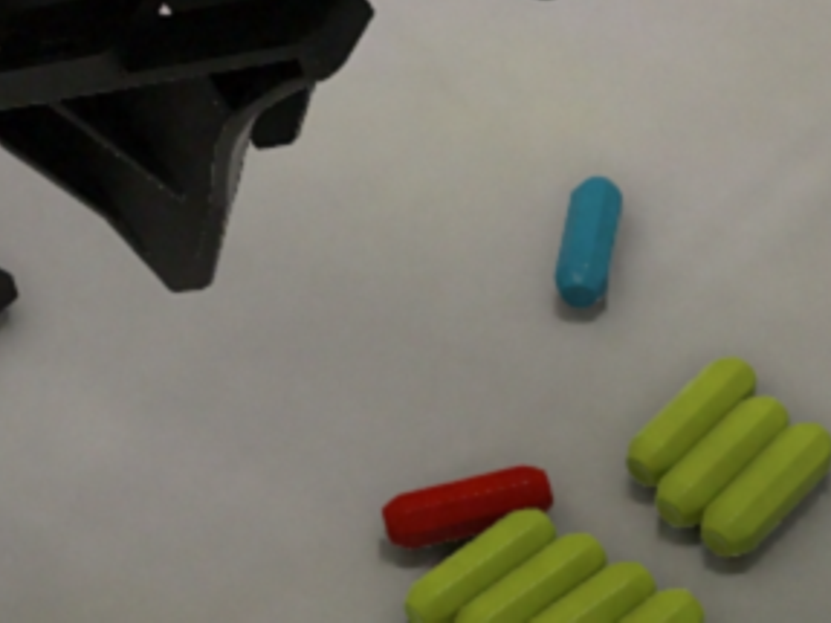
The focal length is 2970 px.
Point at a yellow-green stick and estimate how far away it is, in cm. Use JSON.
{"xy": [710, 401], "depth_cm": 91.7}
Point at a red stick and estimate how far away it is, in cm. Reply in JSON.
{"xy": [406, 520], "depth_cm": 90.8}
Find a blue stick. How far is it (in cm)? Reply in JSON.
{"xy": [592, 198], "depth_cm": 99.2}
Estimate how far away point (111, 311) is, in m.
1.024
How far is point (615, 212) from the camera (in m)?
0.991
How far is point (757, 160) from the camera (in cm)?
101.4
